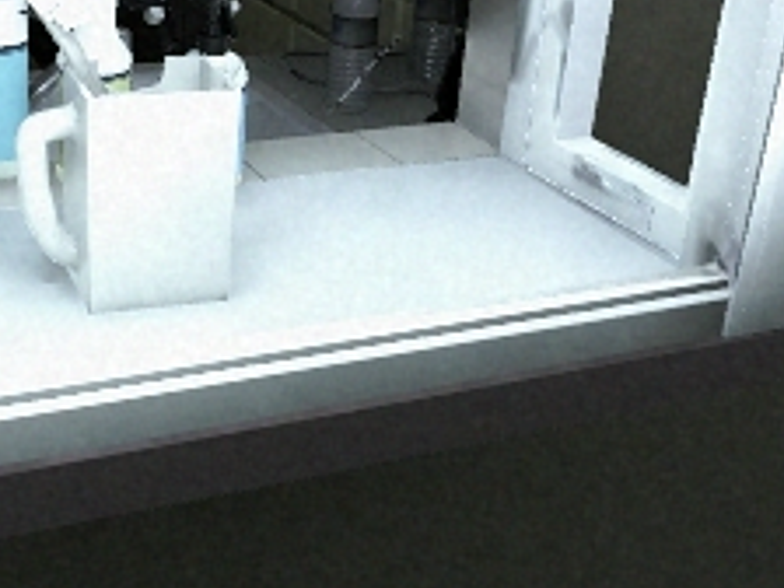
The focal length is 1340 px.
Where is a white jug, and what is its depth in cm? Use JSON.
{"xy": [124, 243], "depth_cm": 101.0}
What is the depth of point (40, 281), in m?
1.074
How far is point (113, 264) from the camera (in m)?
1.014
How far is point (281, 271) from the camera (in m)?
1.112
